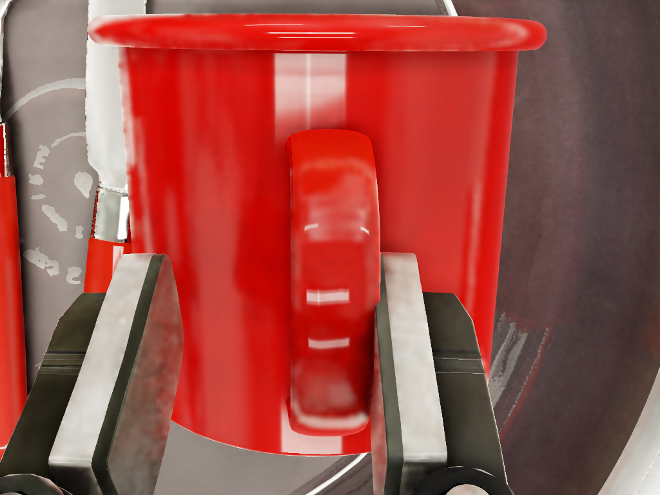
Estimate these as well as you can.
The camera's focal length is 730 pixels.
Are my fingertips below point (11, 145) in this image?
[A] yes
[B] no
[A]
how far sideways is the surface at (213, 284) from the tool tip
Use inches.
Left by 0.4 in.
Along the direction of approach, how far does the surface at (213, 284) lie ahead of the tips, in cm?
1.3 cm.
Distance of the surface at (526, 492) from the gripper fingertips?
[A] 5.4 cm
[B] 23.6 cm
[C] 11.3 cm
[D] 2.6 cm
[C]
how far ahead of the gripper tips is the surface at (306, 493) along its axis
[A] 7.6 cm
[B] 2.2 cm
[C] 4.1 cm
[C]
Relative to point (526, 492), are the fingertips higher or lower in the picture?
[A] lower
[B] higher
[B]
